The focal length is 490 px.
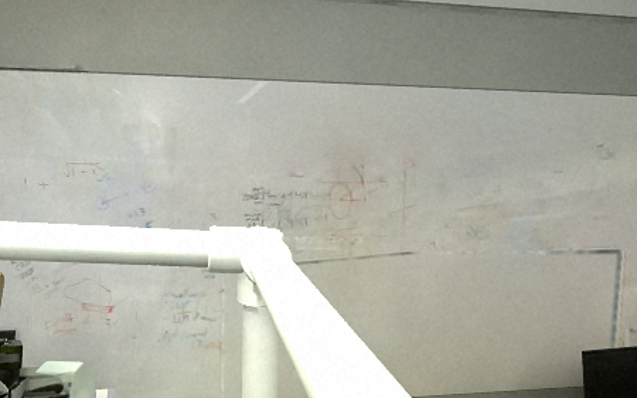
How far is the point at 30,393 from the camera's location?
2.423 ft

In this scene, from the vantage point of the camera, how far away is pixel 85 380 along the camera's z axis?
0.798 metres

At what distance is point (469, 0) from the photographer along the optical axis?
192.1cm

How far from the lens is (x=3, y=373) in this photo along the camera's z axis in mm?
681

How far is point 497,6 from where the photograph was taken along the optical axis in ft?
6.405

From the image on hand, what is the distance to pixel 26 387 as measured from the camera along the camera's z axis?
0.723 metres
